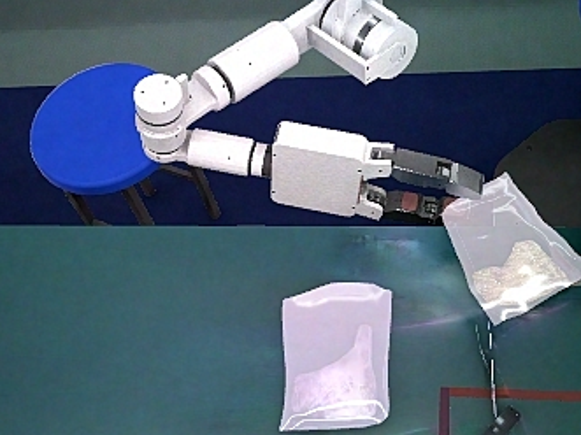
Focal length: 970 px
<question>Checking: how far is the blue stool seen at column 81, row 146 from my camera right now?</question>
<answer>Roughly 1.94 m</answer>
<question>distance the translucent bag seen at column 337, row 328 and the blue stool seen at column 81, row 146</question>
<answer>Roughly 0.85 m</answer>
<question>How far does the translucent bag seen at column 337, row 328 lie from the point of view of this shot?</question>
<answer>Roughly 1.30 m</answer>
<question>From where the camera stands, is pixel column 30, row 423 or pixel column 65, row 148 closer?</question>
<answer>Pixel column 30, row 423</answer>
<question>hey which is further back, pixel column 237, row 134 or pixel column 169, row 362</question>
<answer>Pixel column 237, row 134</answer>
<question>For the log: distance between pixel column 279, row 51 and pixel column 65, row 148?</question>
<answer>Roughly 0.71 m</answer>
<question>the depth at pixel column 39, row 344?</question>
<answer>Roughly 1.38 m</answer>
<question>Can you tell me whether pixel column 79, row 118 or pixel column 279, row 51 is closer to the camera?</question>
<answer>Pixel column 279, row 51</answer>
